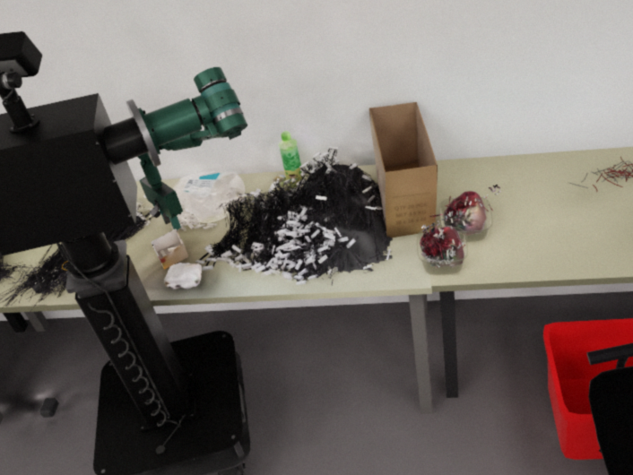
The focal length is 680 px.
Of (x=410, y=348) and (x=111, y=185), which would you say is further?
(x=410, y=348)

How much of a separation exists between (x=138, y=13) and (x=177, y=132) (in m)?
0.697

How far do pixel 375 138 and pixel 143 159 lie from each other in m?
0.722

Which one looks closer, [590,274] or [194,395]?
[590,274]

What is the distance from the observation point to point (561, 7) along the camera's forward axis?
6.478 feet

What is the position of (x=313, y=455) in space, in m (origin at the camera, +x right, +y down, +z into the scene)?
(-0.009, 0.775, 2.481)

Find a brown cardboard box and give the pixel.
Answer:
[398, 156]

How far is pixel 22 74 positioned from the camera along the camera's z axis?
4.954 ft

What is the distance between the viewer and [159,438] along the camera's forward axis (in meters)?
2.198

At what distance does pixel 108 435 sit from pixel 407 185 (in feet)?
4.032

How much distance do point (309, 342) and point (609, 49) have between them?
159.5 centimetres

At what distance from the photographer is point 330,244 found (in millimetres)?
2020

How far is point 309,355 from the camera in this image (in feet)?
9.209

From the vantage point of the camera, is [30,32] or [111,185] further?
[30,32]

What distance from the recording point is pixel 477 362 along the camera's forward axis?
2647mm

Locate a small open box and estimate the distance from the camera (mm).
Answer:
(182, 254), 2216 mm

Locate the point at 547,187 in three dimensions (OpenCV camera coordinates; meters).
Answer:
(0.758, -0.163, 2.204)

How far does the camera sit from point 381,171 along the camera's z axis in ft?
6.784

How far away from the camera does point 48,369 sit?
298.0cm
